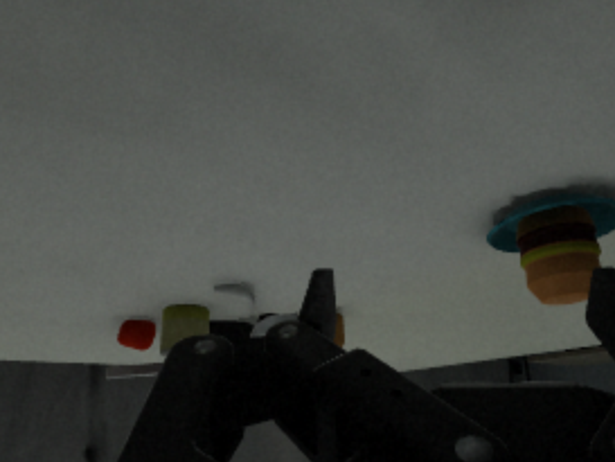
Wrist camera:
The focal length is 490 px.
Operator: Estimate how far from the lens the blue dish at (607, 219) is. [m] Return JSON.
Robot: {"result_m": 0.313}
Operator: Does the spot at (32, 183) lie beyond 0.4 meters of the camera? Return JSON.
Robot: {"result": false}
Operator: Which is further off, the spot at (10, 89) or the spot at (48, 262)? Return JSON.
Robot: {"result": "spot at (48, 262)"}
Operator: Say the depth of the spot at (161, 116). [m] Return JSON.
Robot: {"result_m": 0.222}
